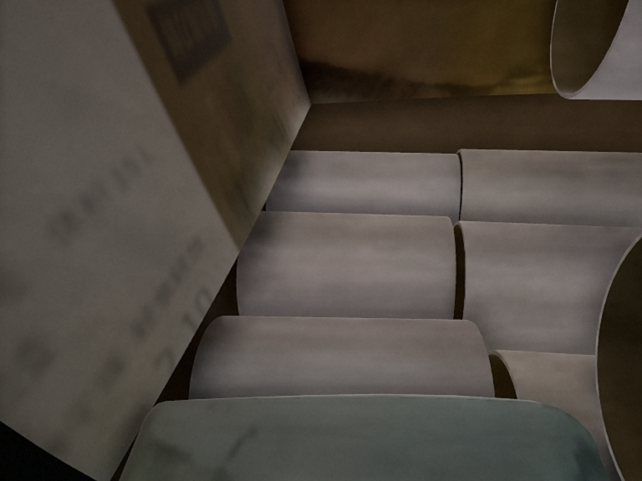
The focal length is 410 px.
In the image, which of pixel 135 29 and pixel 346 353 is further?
pixel 346 353

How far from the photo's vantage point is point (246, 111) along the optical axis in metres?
0.101

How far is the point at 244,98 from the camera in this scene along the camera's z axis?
0.101m

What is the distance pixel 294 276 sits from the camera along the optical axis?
116 mm

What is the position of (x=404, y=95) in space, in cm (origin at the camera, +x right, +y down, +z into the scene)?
(3.0, -5.2, 14.4)

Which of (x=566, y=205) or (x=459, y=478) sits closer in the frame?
(x=459, y=478)

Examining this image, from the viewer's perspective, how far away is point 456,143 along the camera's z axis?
0.564ft

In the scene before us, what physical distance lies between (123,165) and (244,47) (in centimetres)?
6.0

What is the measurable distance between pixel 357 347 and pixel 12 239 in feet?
0.211

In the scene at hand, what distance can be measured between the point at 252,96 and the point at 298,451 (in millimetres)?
85

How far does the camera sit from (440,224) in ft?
0.388

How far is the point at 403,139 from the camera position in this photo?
17.5 centimetres

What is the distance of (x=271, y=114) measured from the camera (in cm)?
11.6

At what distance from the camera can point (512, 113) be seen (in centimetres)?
16.1

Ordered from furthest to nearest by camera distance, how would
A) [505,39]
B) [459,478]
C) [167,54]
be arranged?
[505,39] > [167,54] > [459,478]

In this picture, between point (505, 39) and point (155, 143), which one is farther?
point (505, 39)

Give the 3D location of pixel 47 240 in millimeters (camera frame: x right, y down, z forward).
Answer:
(-32, 0, 48)

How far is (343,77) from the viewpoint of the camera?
5.67 inches

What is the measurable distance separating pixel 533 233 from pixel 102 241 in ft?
0.341

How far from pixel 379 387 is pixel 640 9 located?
85mm

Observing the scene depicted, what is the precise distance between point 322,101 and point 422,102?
0.043 meters

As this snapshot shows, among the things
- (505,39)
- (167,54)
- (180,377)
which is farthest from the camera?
(505,39)

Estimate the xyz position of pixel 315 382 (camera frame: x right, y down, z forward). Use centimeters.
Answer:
(-0.1, 2.9, 8.4)
